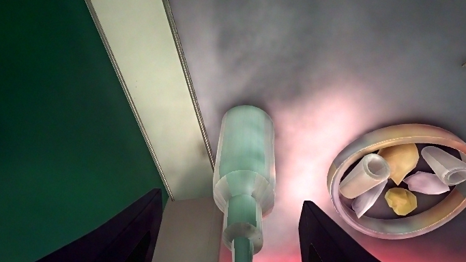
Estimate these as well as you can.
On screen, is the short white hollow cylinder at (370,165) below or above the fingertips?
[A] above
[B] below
A
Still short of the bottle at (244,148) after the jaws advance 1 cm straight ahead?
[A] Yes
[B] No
A
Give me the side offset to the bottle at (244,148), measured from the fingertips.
Right: 0.5 cm
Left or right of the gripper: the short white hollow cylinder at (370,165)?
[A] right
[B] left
A
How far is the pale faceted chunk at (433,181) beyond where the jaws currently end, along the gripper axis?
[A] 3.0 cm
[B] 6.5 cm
B
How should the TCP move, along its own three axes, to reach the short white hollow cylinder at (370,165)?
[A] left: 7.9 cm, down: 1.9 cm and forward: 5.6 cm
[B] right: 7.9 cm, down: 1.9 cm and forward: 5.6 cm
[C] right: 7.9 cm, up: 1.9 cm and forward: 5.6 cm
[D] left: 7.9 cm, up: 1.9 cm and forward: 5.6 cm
B
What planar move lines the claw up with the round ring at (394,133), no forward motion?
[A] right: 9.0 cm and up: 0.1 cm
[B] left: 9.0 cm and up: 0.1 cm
A
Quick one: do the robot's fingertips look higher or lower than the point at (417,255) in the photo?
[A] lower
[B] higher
B
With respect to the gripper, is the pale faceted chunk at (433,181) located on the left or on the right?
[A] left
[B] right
B
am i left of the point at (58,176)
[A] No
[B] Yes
A
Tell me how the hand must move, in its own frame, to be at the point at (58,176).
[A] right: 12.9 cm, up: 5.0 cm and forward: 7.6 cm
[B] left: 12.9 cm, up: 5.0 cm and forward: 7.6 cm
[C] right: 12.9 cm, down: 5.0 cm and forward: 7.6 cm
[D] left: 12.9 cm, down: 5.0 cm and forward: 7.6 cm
D
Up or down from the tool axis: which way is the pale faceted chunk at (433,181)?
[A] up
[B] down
B
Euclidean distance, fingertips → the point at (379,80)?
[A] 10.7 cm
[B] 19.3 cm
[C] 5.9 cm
A
